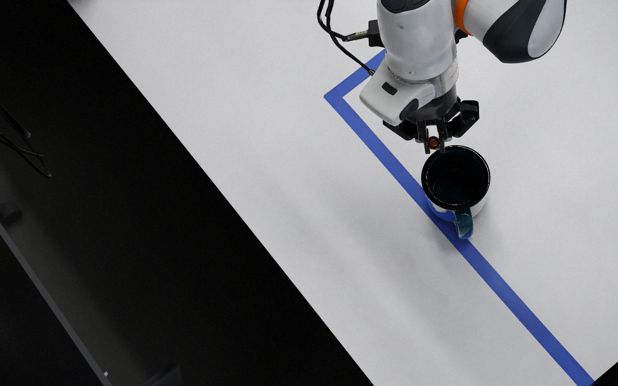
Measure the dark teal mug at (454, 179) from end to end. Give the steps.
Physical size ≈ 12.5 cm
Opposite edges: (442, 219), (466, 146)
Apparent size = √((466 - 442)² + (219 - 146)²) = 77 px
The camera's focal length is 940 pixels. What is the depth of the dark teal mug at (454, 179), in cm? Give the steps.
Depth = focal length · physical size / apparent size = 940 · 12.5 / 77 = 152.6 cm
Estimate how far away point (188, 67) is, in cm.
166.3
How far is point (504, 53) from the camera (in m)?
1.08
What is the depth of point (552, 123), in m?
1.53
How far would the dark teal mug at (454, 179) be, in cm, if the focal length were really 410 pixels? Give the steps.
Depth = focal length · physical size / apparent size = 410 · 12.5 / 77 = 66.6 cm
